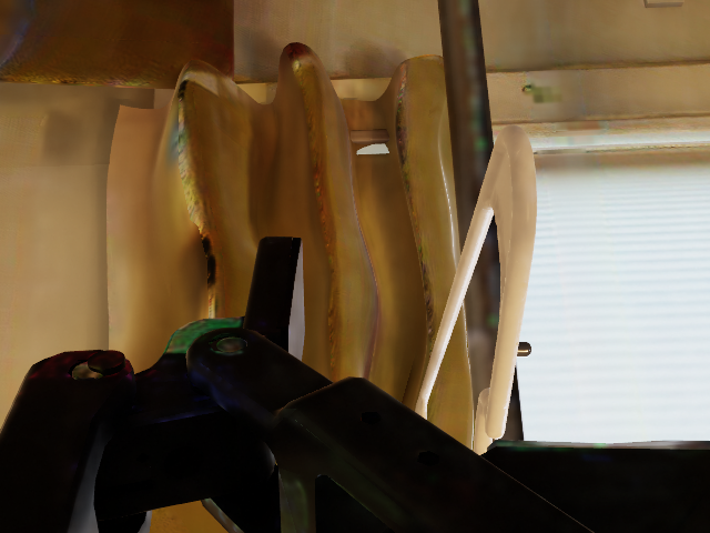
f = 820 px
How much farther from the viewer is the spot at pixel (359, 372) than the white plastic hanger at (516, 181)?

Approx. 909 millimeters.

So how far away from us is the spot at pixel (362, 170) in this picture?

Approx. 1451 millimeters.

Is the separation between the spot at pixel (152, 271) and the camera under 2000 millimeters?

Yes.

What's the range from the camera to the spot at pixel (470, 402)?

Approx. 1124 millimeters.

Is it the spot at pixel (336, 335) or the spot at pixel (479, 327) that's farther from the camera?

The spot at pixel (336, 335).

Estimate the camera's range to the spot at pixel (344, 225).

Approx. 1179 millimeters.

